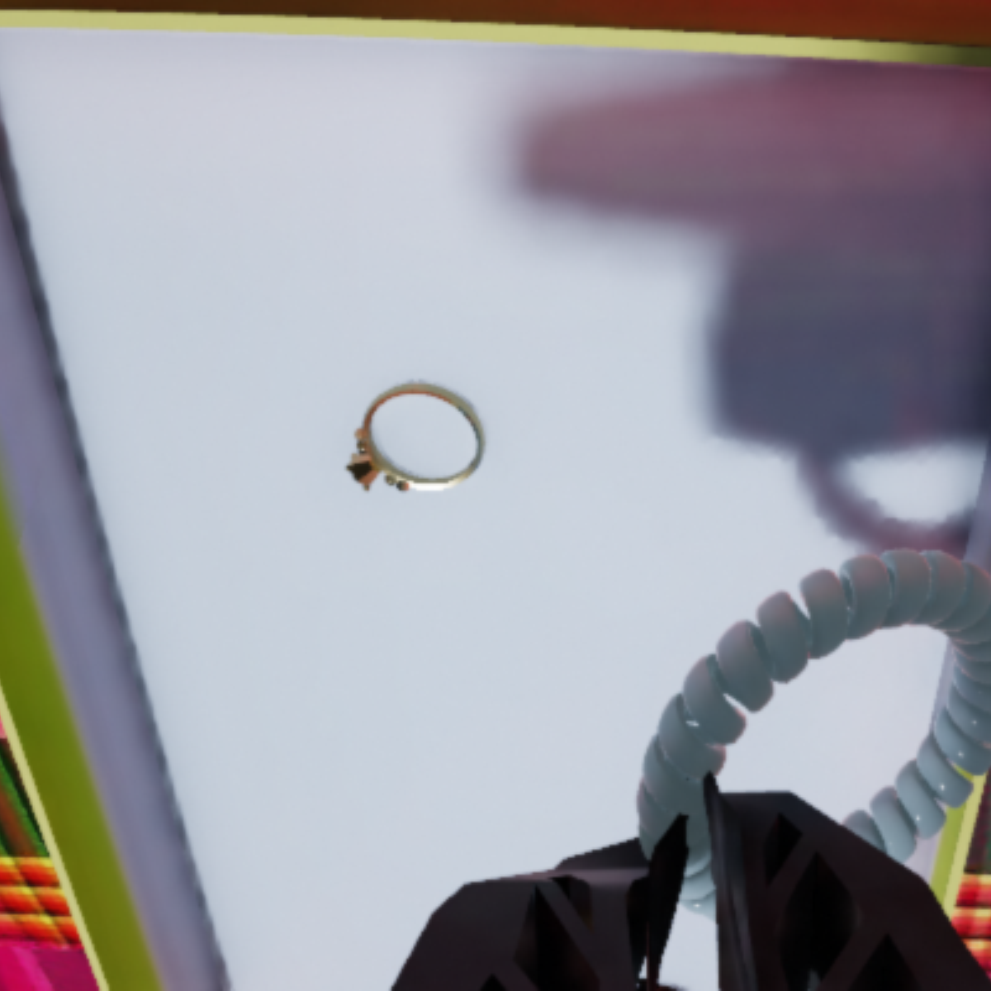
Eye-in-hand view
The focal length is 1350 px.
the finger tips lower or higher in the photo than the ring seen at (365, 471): Lower.
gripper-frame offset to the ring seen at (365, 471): Left: 5 cm, up: 1 cm, forward: 6 cm.
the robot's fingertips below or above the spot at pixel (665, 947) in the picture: Above.
